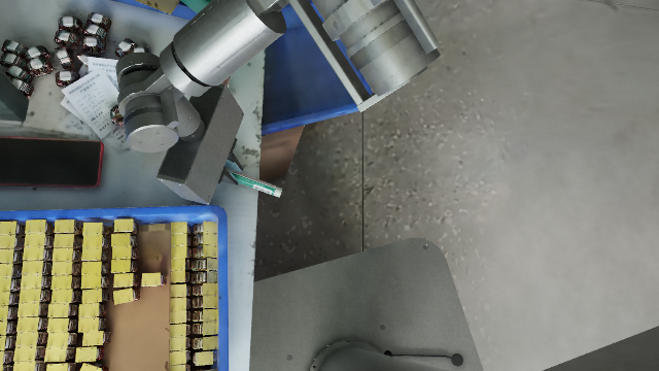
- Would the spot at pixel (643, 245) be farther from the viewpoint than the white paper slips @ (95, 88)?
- Yes.
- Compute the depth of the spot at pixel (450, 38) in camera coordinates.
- 1859 mm.
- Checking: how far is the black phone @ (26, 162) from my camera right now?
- 759 mm.
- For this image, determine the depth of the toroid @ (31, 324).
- 642 mm.
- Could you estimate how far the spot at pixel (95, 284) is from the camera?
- 668 mm.
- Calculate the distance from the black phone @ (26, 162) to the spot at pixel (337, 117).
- 1070 mm.
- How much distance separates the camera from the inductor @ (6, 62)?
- 768 mm.
